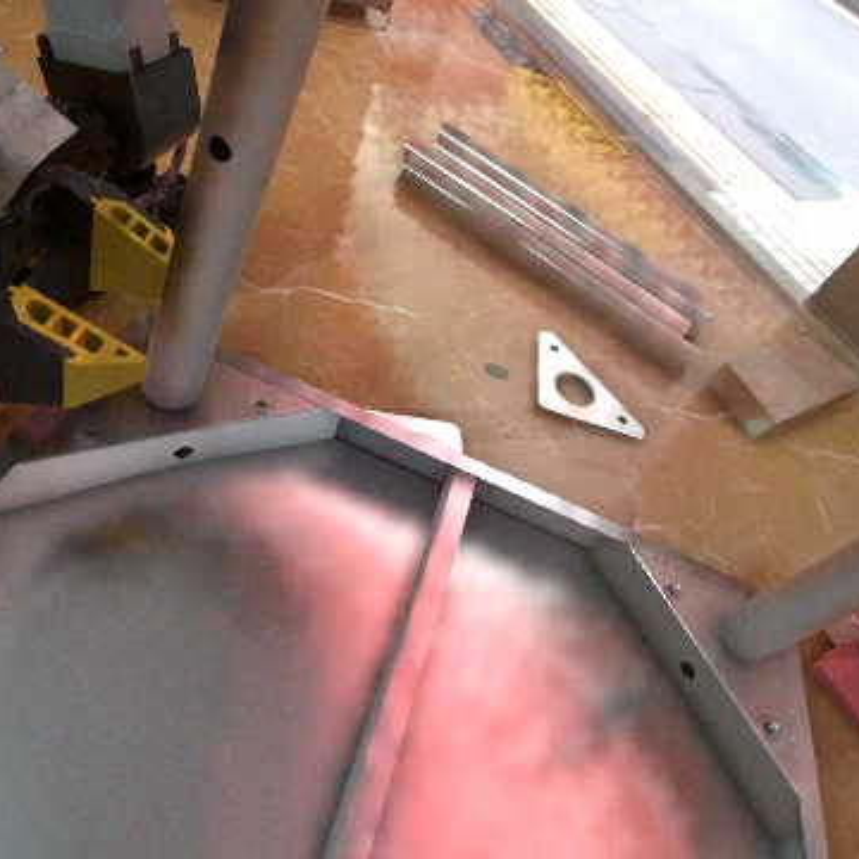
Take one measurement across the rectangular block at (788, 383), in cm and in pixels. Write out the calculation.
True span ≈ 8.7 cm
Edge pixels: (773, 346), (803, 419)
Apparent span = √((803 − 773)² + (419 − 346)²) = 79 px
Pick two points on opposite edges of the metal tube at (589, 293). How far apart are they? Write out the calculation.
True span ≈ 37.0 cm
Edge pixels: (405, 167), (689, 362)
Apparent span = √((689 − 405)² + (362 − 167)²) = 345 px
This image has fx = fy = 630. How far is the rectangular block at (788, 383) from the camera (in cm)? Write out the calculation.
Distance = focal length × true span / apparent span = 630 × 8.7 / 79 = 69.4 cm
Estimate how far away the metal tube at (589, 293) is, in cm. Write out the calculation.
Distance = focal length × true span / apparent span = 630 × 37.0 / 345 = 67.6 cm
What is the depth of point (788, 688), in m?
0.41
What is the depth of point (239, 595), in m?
0.35
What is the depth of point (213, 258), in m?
0.29
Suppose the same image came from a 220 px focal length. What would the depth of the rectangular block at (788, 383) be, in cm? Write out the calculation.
Distance = focal length × true span / apparent span = 220 × 8.7 / 79 = 24.2 cm
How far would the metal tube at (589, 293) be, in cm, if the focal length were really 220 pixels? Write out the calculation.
Distance = focal length × true span / apparent span = 220 × 37.0 / 345 = 23.6 cm
